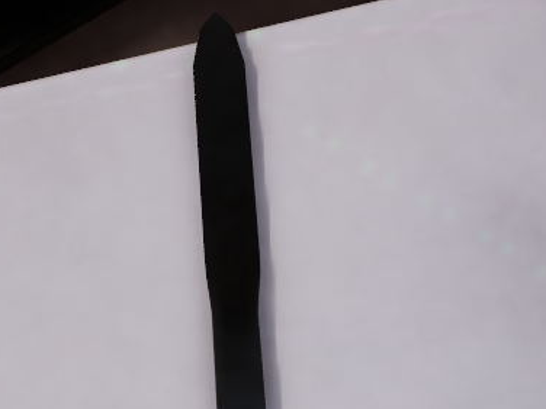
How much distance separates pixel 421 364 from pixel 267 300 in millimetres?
51

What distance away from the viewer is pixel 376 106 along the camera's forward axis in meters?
0.192

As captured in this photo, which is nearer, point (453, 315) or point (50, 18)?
point (453, 315)

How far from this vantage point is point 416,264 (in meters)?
0.193

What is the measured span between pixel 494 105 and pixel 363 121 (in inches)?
1.57

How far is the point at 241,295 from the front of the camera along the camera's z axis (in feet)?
0.623

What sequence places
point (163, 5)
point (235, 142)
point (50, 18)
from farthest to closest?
1. point (163, 5)
2. point (50, 18)
3. point (235, 142)

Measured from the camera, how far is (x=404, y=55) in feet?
0.629

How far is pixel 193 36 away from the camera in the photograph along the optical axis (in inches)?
41.40

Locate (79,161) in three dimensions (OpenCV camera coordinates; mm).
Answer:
(-60, -13, 193)

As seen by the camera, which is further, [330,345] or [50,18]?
[50,18]

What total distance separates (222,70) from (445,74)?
0.068 m

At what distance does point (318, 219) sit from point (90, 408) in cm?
9.3

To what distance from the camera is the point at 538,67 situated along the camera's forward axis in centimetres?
19.2

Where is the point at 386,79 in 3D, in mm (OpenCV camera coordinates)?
(35, -38, 192)

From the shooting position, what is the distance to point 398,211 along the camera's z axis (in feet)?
0.633

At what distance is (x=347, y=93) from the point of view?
19.2 cm
